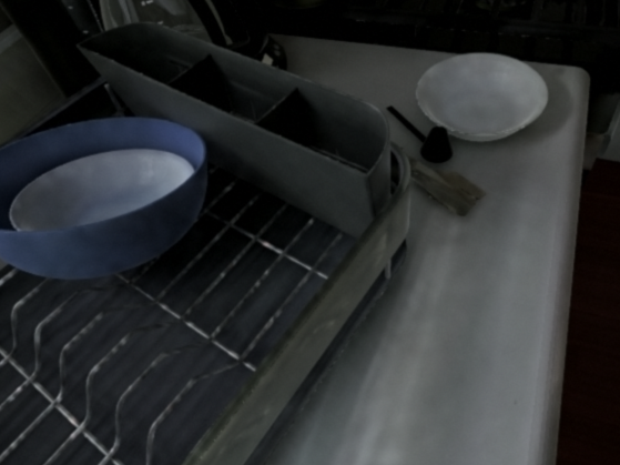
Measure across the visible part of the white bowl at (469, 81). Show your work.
Physical size ~ 13.5 cm
Edges: (417, 97), (547, 97)
Apparent size = 547 - 417 = 130 px
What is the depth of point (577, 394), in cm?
119.6
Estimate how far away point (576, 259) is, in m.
1.435
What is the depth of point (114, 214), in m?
0.399
